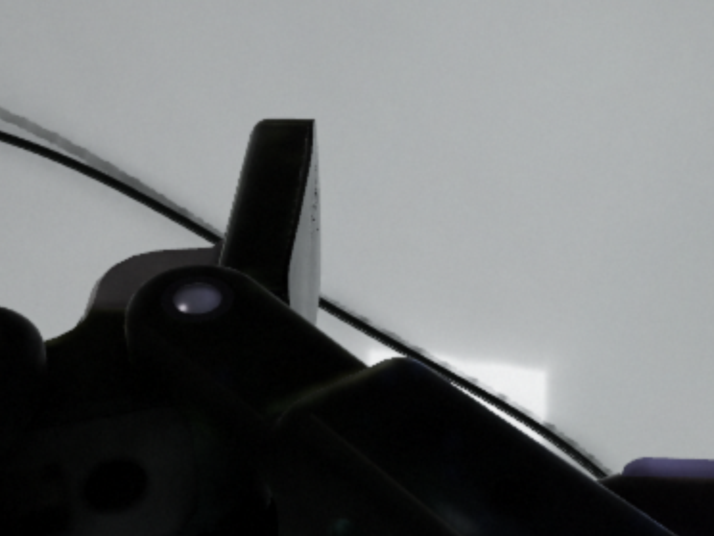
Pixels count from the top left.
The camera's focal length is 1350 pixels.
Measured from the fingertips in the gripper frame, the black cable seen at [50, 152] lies 17.4 cm left, 15.3 cm down and 30.8 cm forward.
